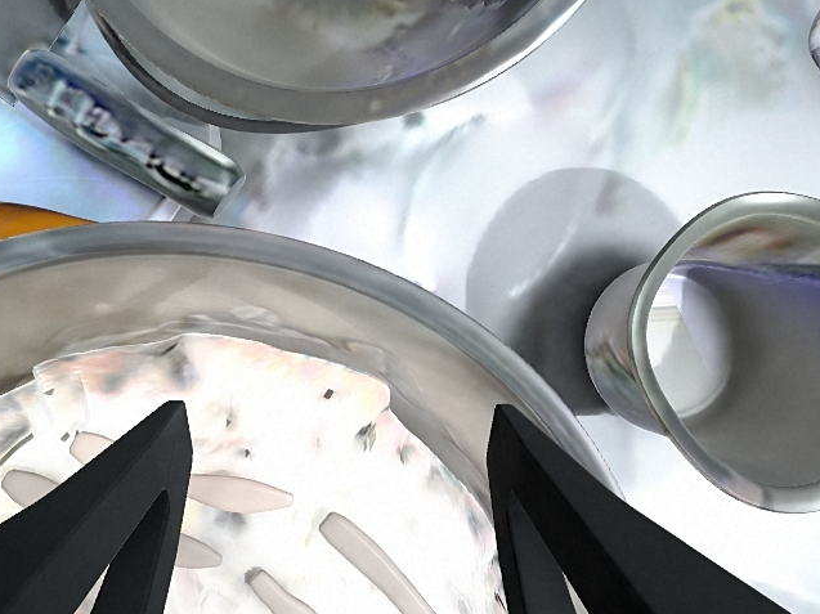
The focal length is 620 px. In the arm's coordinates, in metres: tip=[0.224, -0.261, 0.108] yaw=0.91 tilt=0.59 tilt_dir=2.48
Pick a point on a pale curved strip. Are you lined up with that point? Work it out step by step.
Pale curved strip: pixel (354, 548)
Spot straight below the gripper: (344, 355)
Gap right in the picture ≈ 0.007 m
Gap up in the picture ≈ -0.078 m
Picture right, in the arm's axes = (cos(yaw), sin(yaw)) = (cos(0.91), sin(0.91)) = (0.614, 0.790)
Picture up, in the arm's axes = (-sin(yaw), cos(yaw)) = (-0.790, 0.614)
Move = gap right × picture right + gap up × picture up = 0.007 × (0.614, 0.790) + (-0.078) × (-0.790, 0.614) = (0.066, -0.042) m
Target = tip + move = (0.224, -0.261) + (0.066, -0.042) = (0.290, -0.303) m
Length of the move = √(0.066² + (-0.042)²) = 0.078 m
Lined up (within 0.02 m)? 0.078 ≥ 0.02, so no
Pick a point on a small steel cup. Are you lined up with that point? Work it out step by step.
Small steel cup: pixel (724, 348)
Spot straight below the gripper: (344, 355)
Gap right in the picture ≈ 0.206 m
Gap up in the picture ≈ 0.004 m
Picture right, in the arm's axes = (cos(yaw), sin(yaw)) = (cos(0.91), sin(0.91)) = (0.614, 0.790)
Picture up, in the arm's axes = (-sin(yaw), cos(yaw)) = (-0.790, 0.614)
Move = gap right × picture right + gap up × picture up = 0.206 × (0.614, 0.790) + 0.004 × (-0.790, 0.614) = (0.123, 0.165) m
Target = tip + move = (0.224, -0.261) + (0.123, 0.165) = (0.347, -0.096) m
Length of the move = √(0.123² + 0.165²) = 0.206 m
Lined up (within 0.02 m)? 0.206 ≥ 0.02, so no
